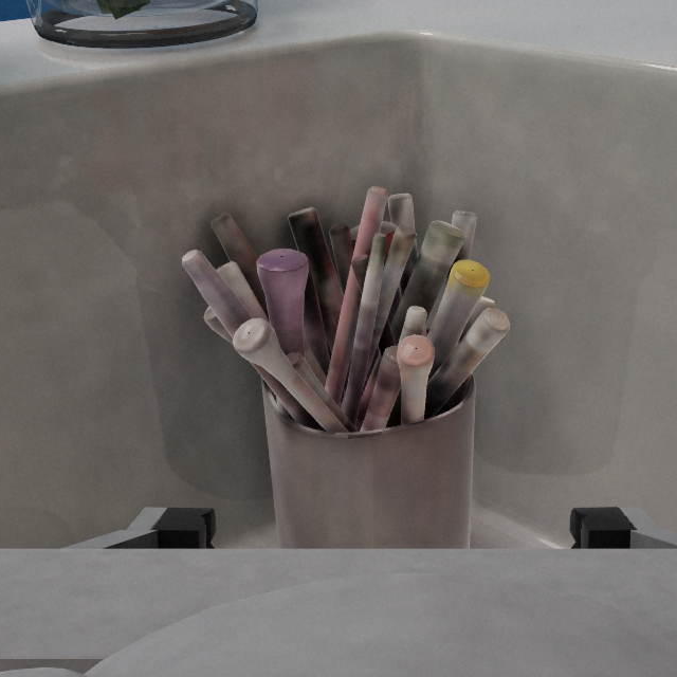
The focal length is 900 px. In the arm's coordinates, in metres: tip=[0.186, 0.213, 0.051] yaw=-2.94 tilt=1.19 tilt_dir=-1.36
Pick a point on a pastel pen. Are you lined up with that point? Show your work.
Pastel pen: pixel (258, 345)
Spot straight below the gripper: below the image
Error right in the image ≈ -0.034 m
Error up in the image ≈ 0.050 m
Image right, in the arm's axes = (cos(yaw), sin(yaw)) = (cos(-2.94), sin(-2.94)) = (-0.980, -0.200)
Image up, in the arm's axes = (-sin(yaw), cos(yaw)) = (0.200, -0.980)
Move = error right × image right + error up × image up = -0.034 × (-0.980, -0.200) + 0.050 × (0.200, -0.980) = (0.043, -0.042) m
New position = tip + move = (0.186, 0.213) + (0.043, -0.042) = (0.229, 0.171) m
Distance to move = √(0.043² + (-0.042)²) = 0.060 m
Lined up (within 0.02 m)? 0.060 ≥ 0.02, so no
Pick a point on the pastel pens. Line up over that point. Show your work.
Pastel pens: pixel (198, 270)
Spot straight below the gripper: below the image
Error right in the image ≈ -0.052 m
Error up in the image ≈ 0.070 m
Image right, in the arm's axes = (cos(yaw), sin(yaw)) = (cos(-2.94), sin(-2.94)) = (-0.980, -0.200)
Image up, in the arm's axes = (-sin(yaw), cos(yaw)) = (0.200, -0.980)
Move = error right × image right + error up × image up = -0.052 × (-0.980, -0.200) + 0.070 × (0.200, -0.980) = (0.065, -0.058) m
New position = tip + move = (0.186, 0.213) + (0.065, -0.058) = (0.251, 0.155) m
Distance to move = √(0.065² + (-0.058)²) = 0.087 m
Lined up already (within 0.02 m)? 0.087 ≥ 0.02, so no
